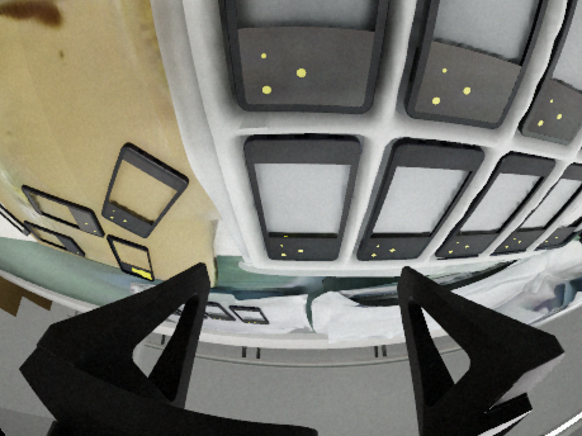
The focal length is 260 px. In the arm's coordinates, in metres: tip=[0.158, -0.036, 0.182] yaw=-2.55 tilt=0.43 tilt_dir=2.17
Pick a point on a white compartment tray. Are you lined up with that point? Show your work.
White compartment tray: at (226, 123)
Spot straight below the gripper: (305, 155)
Error right in the picture: about -0.046 m
Error up in the picture: about 0.028 m
Picture right, in the arm's axes = (cos(yaw), sin(yaw)) = (cos(-2.55), sin(-2.55)) = (-0.830, -0.558)
Picture up, in the arm's axes = (-sin(yaw), cos(yaw)) = (0.558, -0.830)
Move = error right * picture right + error up * picture up = -0.046 * (-0.830, -0.558) + 0.028 * (0.558, -0.830) = (0.054, 0.002) m
Goal = tip + move = (0.158, -0.036) + (0.054, 0.002) = (0.212, -0.034) m
Length of the move = sqrt(0.054^2 + 0.002^2) = 0.054 m
Lined up (within 0.02 m)? 0.054 >= 0.02, so no
